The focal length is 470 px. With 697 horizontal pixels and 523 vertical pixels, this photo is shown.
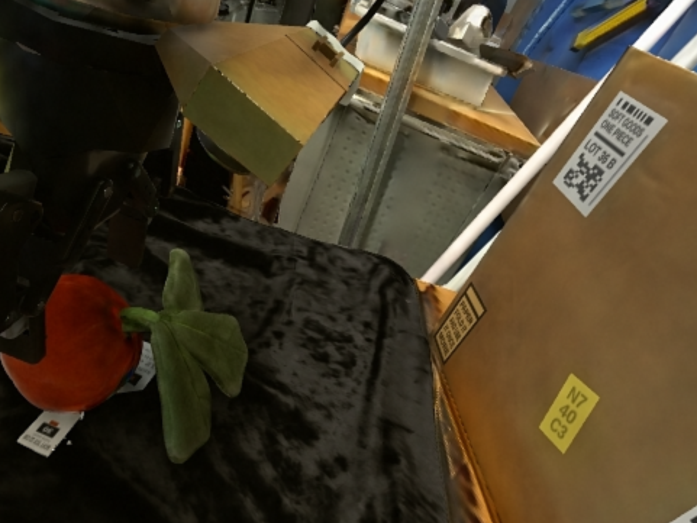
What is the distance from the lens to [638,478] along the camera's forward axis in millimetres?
264

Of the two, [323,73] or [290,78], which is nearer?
[290,78]

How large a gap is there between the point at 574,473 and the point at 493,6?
4.088ft

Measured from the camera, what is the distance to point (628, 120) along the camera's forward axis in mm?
321

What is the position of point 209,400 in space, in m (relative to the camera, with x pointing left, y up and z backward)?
(0.095, -0.095, -0.318)

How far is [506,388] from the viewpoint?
0.374m

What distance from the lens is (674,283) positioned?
0.883 ft

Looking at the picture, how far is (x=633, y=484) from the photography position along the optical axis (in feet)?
0.873

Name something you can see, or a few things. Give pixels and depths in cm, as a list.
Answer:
- vegetable plushy (107, 335): 27.8 cm
- metal rail (396, 107): 89.5 cm

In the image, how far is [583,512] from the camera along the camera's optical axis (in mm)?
291

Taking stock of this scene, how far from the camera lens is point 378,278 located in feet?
1.693

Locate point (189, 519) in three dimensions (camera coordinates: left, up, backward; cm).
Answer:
(9.3, -15.0, -26.9)

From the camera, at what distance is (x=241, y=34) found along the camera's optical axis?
179 mm

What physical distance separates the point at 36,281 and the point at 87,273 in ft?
0.633

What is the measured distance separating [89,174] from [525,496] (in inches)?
13.51

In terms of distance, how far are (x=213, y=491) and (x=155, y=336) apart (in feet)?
0.335

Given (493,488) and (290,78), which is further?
(493,488)

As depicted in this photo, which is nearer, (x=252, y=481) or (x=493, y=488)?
(x=252, y=481)
